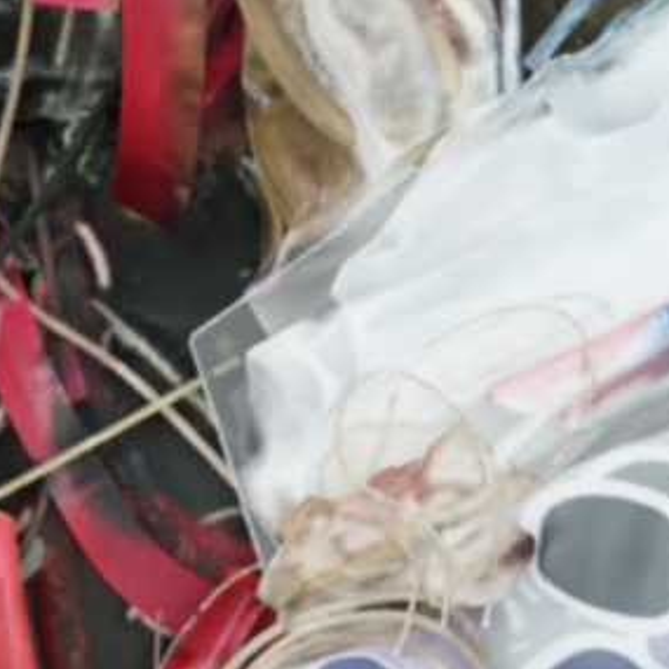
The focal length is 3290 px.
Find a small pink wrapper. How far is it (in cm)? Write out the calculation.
Pixel: (660, 346)
Edge pixels: (619, 326), (657, 405)
Span in the image = √((657 - 619)² + (405 - 326)²) = 88 px
Actual span ≈ 2.9 cm
Distance = focal length · actual span / span in the image = 3290 · 2.9 / 88 = 108.4 cm
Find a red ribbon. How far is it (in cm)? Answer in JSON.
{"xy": [151, 592], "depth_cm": 109.2}
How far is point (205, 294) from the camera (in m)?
1.13
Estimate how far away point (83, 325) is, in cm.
112.7
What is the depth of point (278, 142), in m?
1.08
